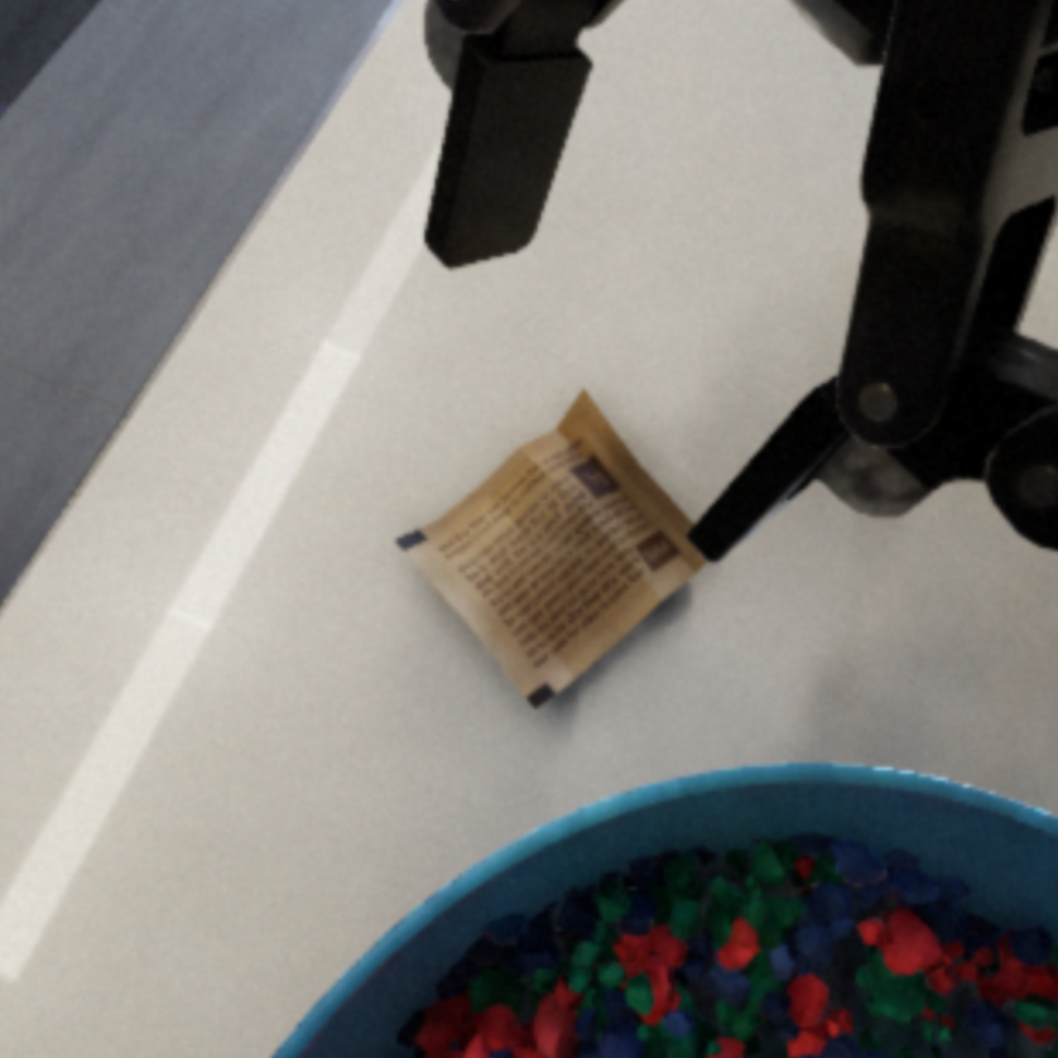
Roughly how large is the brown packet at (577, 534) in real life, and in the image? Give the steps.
Physical span ≈ 5.5 cm
Edges: (469, 623), (650, 476)
Span in the image = √((650 - 469)² + (623 - 476)²) = 233 px
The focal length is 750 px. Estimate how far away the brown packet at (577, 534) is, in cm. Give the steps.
Depth = focal length × physical span / span in the image = 750 × 5.5 / 233 = 17.7 cm
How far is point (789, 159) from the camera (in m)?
0.22
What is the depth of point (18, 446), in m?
1.10
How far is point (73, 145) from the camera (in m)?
1.27
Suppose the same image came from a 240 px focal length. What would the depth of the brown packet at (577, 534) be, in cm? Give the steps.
Depth = focal length × physical span / span in the image = 240 × 5.5 / 233 = 5.7 cm
